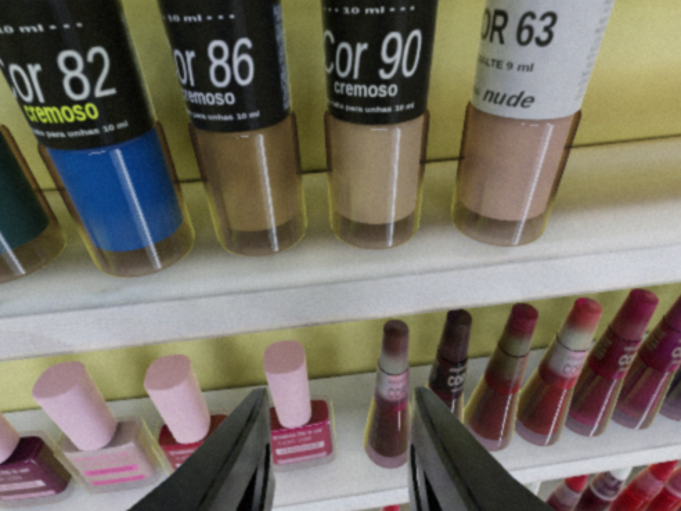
The distance of the brown polish bottle at <263, 215> from the nail polish bottle at <11, 468> is about 17.4 cm.
As far as I can tell, the nail polish bottle at <11, 468> is 17.3 cm from the camera.
In this image, the depth of pixel <274, 22> is roughly 8.4 cm.
Measured from the camera, pixel <101, 39> is 7.8 cm away.
In the real scene, pixel <277, 39> and the teal polish bottle at <7, 230> are separated by 8.7 cm, point to point.
The brown polish bottle at <263, 215> sits deeper in the scene than pixel <190, 74>, by 2.1 cm.
The teal polish bottle at <7, 230> sits 10.2 cm from the camera.
The 3D distance between pixel <274, 22> and pixel <85, 51> comes to 3.9 cm.
